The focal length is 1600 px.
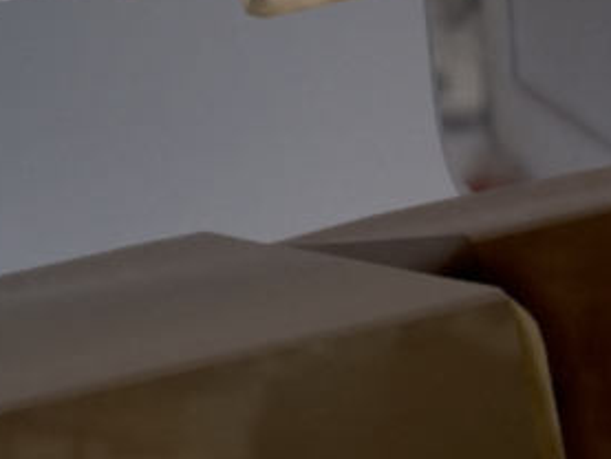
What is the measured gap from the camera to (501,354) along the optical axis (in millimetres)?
109

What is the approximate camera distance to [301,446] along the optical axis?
0.348 ft

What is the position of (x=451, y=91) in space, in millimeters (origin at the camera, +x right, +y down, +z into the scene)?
(60, -57, 674)

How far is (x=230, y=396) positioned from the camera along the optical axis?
0.10 meters

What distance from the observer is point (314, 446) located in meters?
0.11

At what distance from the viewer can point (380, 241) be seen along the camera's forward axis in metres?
0.16

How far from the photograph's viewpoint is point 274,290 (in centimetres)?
14.1

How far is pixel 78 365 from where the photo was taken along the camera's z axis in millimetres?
118

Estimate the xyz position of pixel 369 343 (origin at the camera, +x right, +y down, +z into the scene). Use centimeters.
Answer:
(0.4, 0.8, 10.7)

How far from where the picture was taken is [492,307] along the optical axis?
109mm

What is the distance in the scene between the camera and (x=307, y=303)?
0.419 ft
